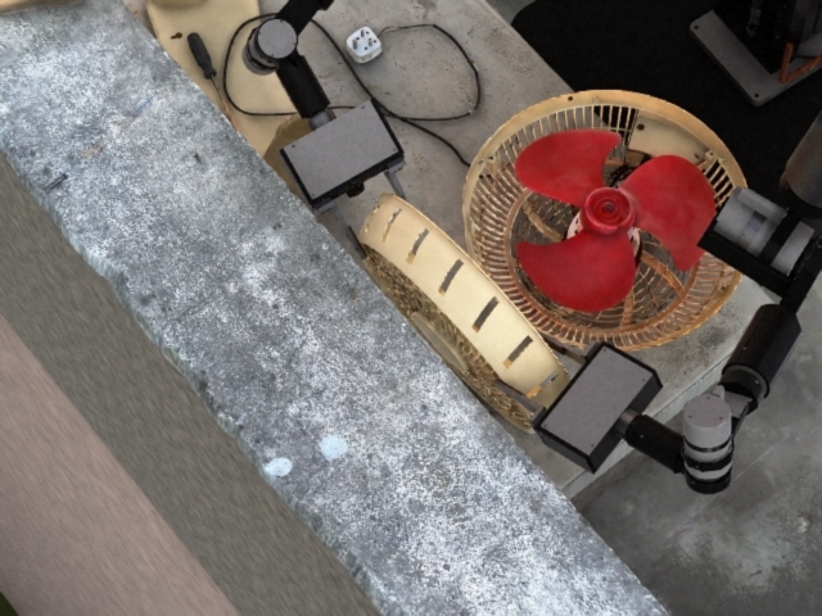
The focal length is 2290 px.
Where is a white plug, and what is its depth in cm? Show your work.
Location: (365, 45)
Opposite edges: (351, 55), (376, 36)
Apparent size = √((376 - 351)² + (55 - 36)²) = 31 px
Physical size ≈ 4.7 cm
Depth = focal length × physical size / apparent size = 2290 × 4.7 / 31 = 347.2 cm
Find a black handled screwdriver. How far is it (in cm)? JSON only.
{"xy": [206, 62], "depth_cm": 336.1}
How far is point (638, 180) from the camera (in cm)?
312.1
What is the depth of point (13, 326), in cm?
375.4
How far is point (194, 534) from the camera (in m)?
3.452
